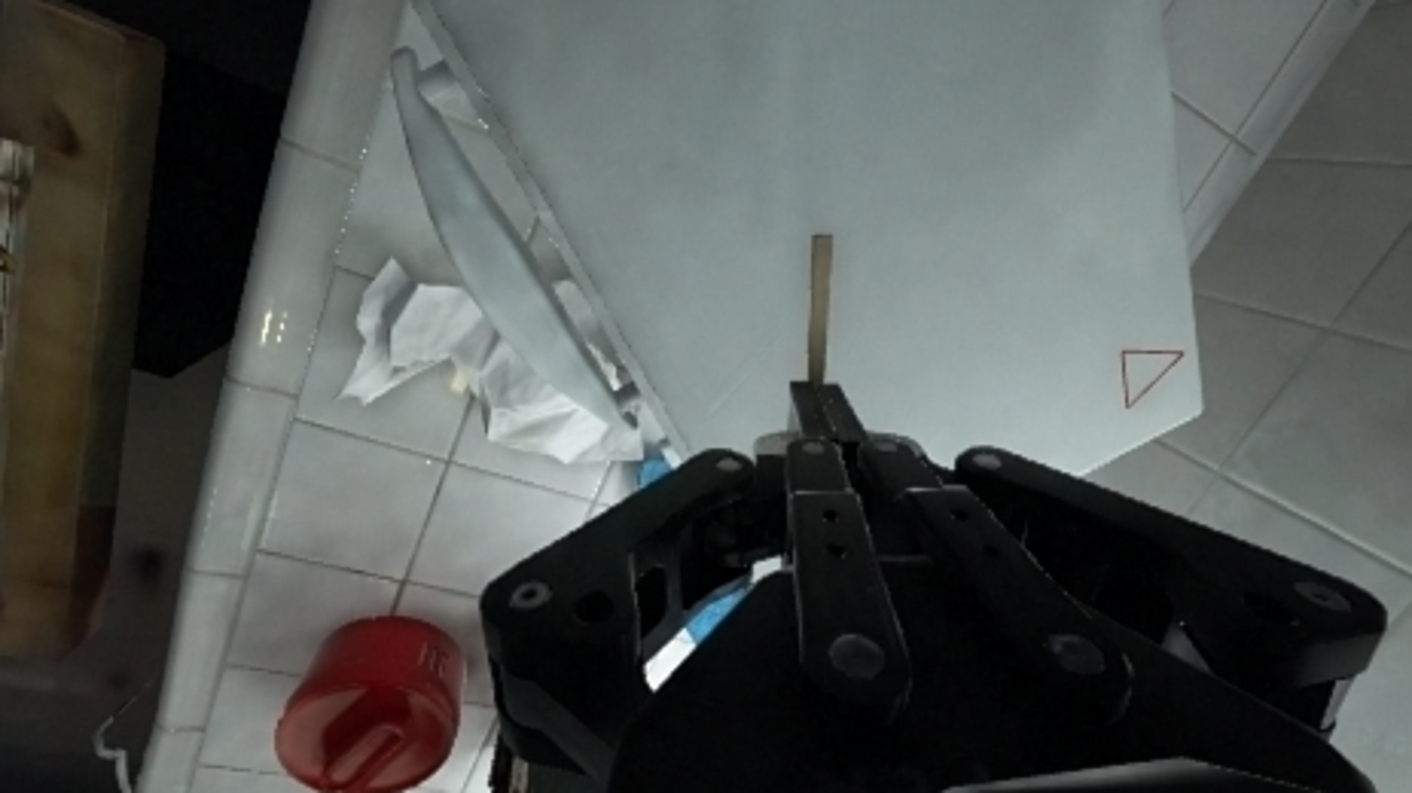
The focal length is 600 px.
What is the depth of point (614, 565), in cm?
9.1
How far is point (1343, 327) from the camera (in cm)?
37.9
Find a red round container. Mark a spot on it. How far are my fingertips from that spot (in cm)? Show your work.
Where the fingertips would meet: at (817, 417), depth: about 17.1 cm
Red round container: at (324, 742), depth: about 43.0 cm
Forward = object depth - fingertip depth = 43.0 - 17.1 = 25.9 cm
Right of the fingertips: about -29.8 cm
Down from the fingertips: about 25.5 cm
Straight-line distance = sqrt(forward^2 + right^2 + down^2) = sqrt(25.9^2 + (-29.8)^2 + 25.5^2) = 47.0 cm
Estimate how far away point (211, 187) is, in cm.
78.6
